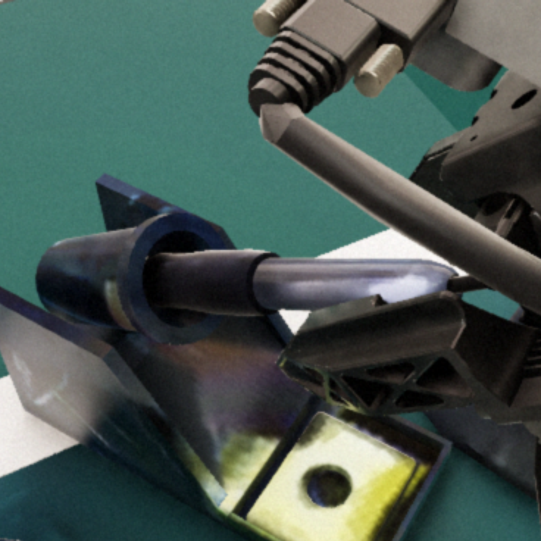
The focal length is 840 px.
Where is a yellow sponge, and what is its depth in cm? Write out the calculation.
Position in the image: (377, 462)
Edge pixels: (283, 463), (384, 521)
Span in pixels = sqrt((384 - 283)^2 + (521 - 463)^2) = 116 px
True span ≈ 4.9 cm
Distance = focal length * true span / span in pixels = 840 * 4.9 / 116 = 35.5 cm
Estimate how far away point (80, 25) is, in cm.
55.7
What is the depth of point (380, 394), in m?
0.19
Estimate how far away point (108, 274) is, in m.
0.29
